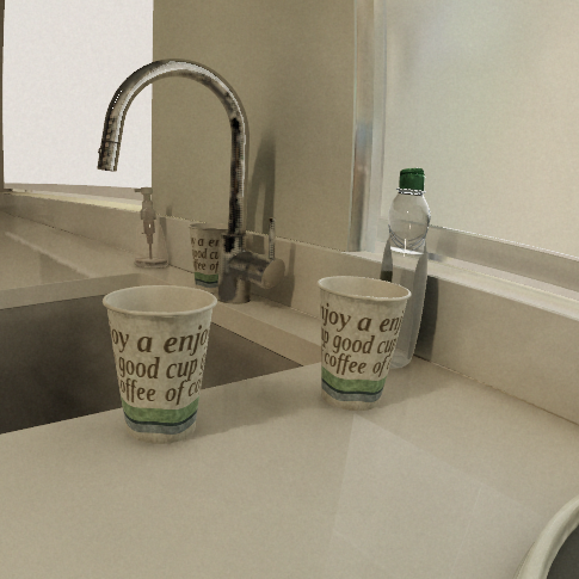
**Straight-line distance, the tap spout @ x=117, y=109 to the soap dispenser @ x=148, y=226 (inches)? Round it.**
17 inches

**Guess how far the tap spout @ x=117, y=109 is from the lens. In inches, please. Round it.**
26 inches

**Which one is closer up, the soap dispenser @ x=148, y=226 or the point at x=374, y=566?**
the point at x=374, y=566

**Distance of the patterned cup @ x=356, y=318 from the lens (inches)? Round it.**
18 inches

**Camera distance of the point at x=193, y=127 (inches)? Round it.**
41 inches

